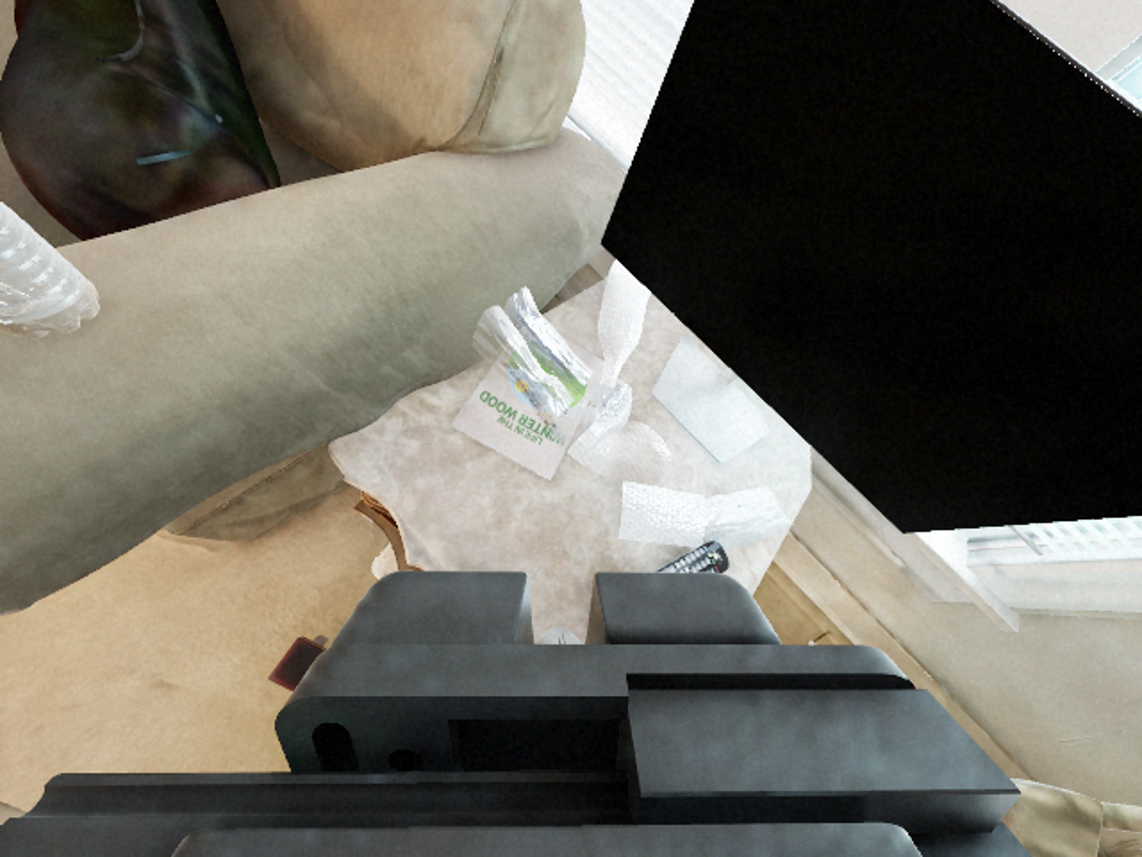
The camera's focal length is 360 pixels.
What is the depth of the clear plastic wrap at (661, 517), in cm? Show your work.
True size ≈ 7.6 cm
Edges: (659, 542), (665, 489)
Size in pixels = √((665 - 659)² + (542 - 489)²) = 53 px
Depth = focal length × true size / size in pixels = 360 × 7.6 / 53 = 51.6 cm
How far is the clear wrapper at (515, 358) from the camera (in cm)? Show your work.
True size ≈ 15.8 cm
Edges: (480, 320), (562, 410)
Size in pixels = √((562 - 480)² + (410 - 320)²) = 122 px
Depth = focal length × true size / size in pixels = 360 × 15.8 / 122 = 46.6 cm
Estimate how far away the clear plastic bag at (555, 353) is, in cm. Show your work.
True size ≈ 15.9 cm
Edges: (510, 297), (583, 388)
Size in pixels = √((583 - 510)² + (388 - 297)²) = 117 px
Depth = focal length × true size / size in pixels = 360 × 15.9 / 117 = 48.9 cm
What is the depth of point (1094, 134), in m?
0.229
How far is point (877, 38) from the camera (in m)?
0.263
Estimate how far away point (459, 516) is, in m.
0.438
